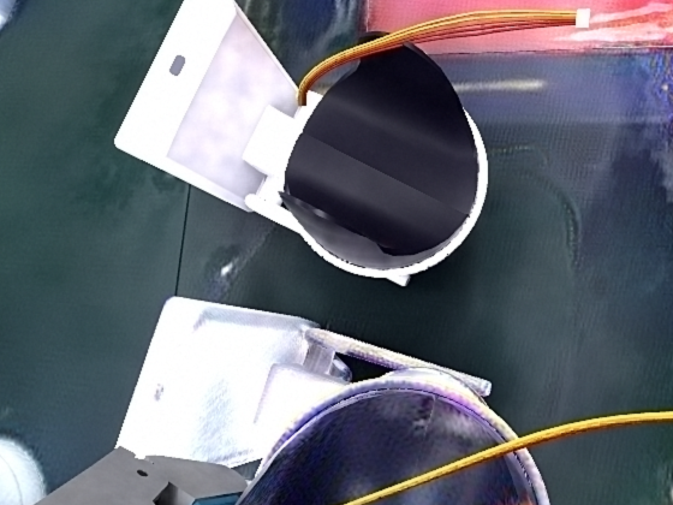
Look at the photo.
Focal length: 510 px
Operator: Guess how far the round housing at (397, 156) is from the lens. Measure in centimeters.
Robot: 27.5 centimeters
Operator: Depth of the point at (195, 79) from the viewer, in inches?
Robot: 11.5 inches
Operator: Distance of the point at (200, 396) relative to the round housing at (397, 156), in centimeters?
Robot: 16.1 centimeters
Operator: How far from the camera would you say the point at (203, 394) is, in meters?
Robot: 0.279 meters
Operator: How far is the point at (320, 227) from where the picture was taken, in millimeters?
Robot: 223 millimeters
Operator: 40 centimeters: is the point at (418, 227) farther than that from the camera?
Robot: No
